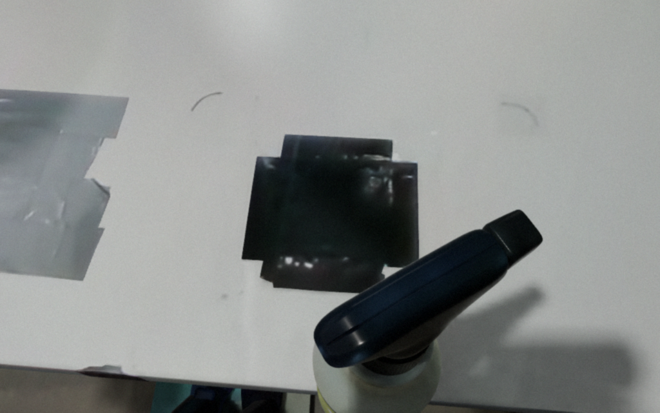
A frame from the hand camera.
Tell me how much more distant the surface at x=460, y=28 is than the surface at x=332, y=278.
Roughly 12.8 cm.
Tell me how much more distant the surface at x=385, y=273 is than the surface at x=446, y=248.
Roughly 25.5 cm.
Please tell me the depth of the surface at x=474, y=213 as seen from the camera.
Roughly 44.6 cm.
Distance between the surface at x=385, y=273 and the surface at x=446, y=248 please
Roughly 25.8 cm.
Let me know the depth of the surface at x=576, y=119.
Roughly 49.3 cm.
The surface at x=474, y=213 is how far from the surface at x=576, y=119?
Roughly 15.4 cm.
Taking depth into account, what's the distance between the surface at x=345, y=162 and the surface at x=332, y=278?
Roughly 11.4 cm.
